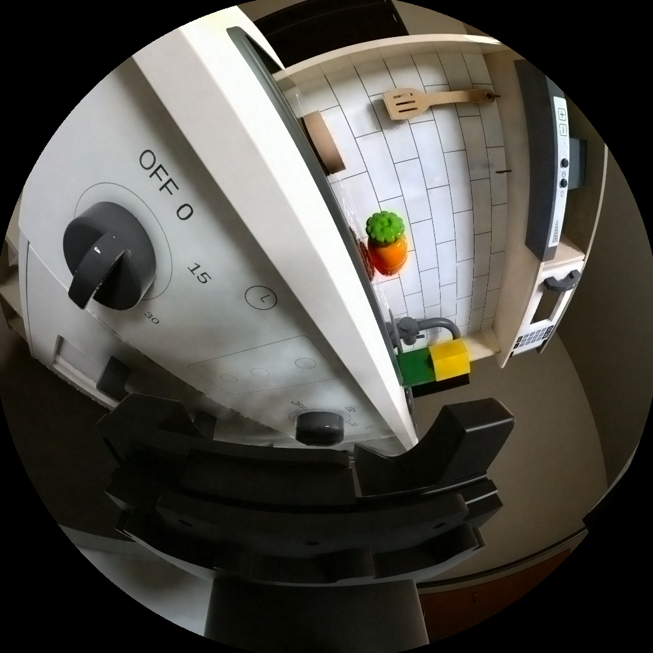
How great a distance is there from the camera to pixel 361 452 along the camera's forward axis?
120mm

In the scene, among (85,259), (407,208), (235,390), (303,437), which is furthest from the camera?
(407,208)

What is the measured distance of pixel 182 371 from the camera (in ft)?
0.40

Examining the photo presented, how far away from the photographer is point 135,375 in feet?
0.44

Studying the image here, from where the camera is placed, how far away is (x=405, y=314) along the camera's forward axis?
464mm

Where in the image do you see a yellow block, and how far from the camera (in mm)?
(443, 361), 218 mm

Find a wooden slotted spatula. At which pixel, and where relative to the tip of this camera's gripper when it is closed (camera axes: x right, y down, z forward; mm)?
(433, 98), offset (131, -345, 6)

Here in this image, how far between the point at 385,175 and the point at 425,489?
32.6 cm

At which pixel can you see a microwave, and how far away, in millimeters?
[562,280], 243 millimeters

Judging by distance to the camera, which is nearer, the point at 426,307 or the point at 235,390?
the point at 235,390

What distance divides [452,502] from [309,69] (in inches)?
11.19

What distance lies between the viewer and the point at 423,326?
1.428 feet

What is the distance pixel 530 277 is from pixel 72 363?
0.68m

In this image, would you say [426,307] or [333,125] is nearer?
[333,125]

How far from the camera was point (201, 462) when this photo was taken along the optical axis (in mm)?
32

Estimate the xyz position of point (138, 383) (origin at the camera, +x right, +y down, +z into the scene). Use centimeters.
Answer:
(-16.2, 4.9, 14.8)

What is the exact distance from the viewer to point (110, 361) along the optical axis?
11.1cm

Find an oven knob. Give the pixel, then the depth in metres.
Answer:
[316,427], 0.155 metres

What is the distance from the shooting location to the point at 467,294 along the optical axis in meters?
0.41

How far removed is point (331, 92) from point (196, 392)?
0.34m

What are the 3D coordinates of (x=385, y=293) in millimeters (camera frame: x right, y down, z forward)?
(111, -62, 420)
